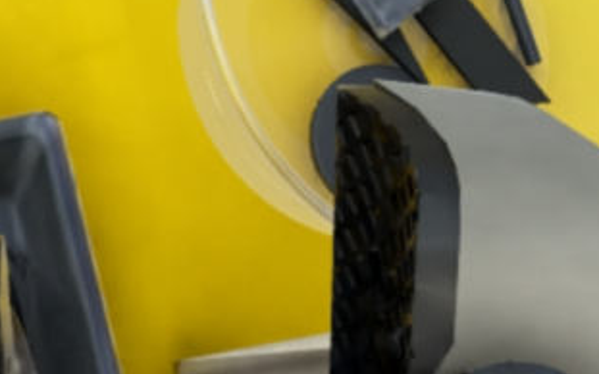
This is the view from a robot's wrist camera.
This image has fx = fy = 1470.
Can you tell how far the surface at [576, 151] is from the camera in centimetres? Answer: 9.4 cm
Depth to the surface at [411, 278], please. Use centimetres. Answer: 9.4 cm
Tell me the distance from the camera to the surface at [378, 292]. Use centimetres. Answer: 10.3 cm
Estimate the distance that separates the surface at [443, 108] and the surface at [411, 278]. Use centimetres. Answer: 1.2 cm
